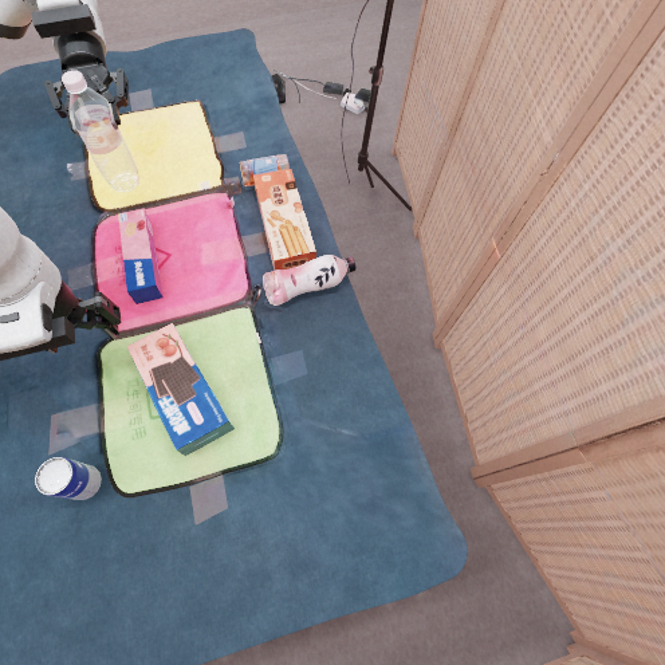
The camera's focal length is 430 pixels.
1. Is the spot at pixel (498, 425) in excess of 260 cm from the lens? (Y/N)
N.
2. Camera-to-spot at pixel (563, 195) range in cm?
Approximately 85.9 cm.
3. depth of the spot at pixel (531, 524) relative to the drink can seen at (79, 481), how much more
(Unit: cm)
Approximately 61.1 cm.
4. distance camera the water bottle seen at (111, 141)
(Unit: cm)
Approximately 73.1 cm.
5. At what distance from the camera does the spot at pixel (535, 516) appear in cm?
Approximately 118.8 cm.
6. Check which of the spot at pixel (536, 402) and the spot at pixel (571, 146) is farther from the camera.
The spot at pixel (536, 402).
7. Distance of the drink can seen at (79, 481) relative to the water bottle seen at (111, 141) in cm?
Approximately 57.0 cm.
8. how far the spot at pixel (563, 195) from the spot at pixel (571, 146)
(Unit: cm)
Approximately 8.6 cm.
